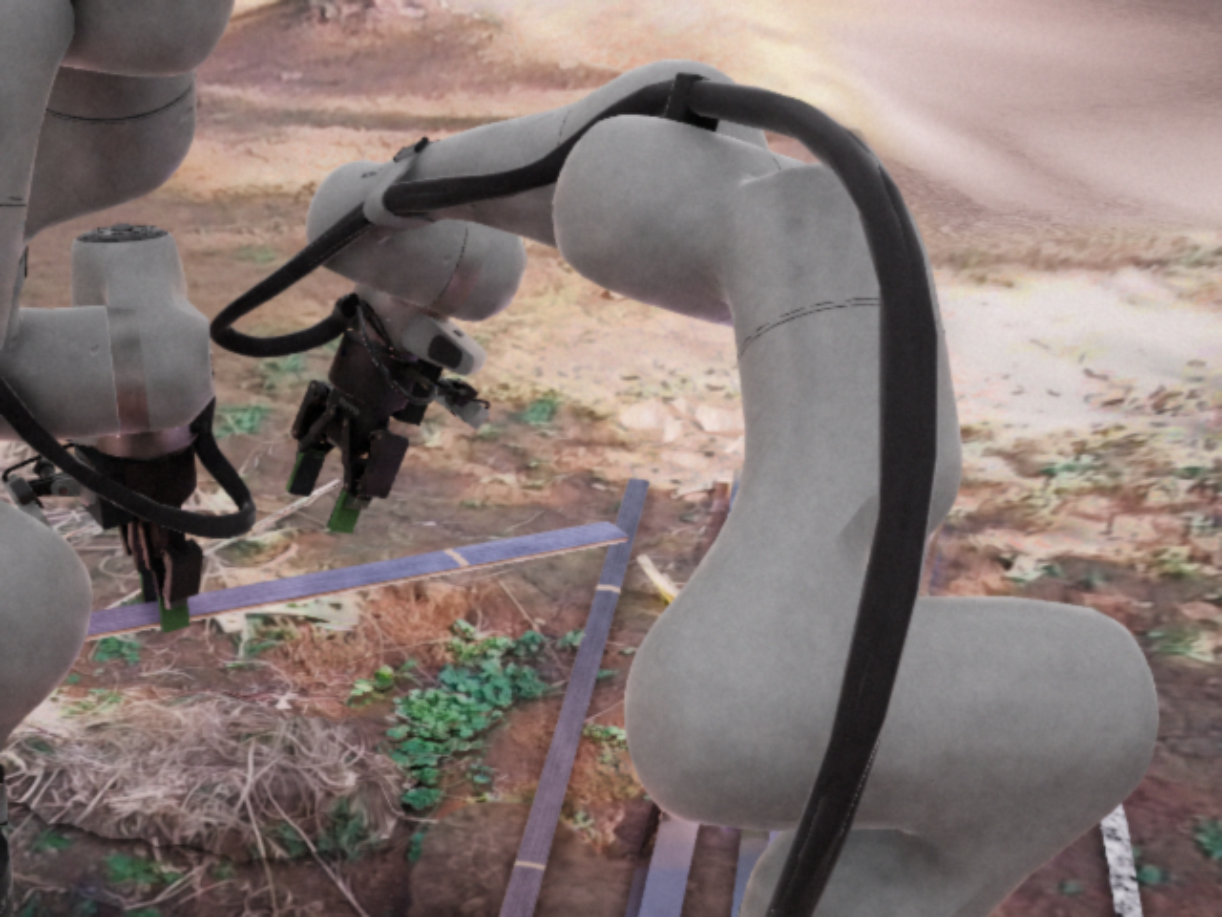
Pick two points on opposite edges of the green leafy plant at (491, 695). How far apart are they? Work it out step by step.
True size ≈ 5.2 cm
Edges: (466, 702), (517, 690)
Size in pixels = √((517 - 466)² + (702 - 690)²) = 52 px
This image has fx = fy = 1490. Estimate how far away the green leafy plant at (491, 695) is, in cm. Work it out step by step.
Depth = focal length × true size / size in pixels = 1490 × 5.2 / 52 = 149.0 cm
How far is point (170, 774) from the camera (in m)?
1.314
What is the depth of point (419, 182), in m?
1.037
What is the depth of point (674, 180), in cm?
82.6
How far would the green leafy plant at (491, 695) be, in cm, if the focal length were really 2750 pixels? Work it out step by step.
Depth = focal length × true size / size in pixels = 2750 × 5.2 / 52 = 275.0 cm
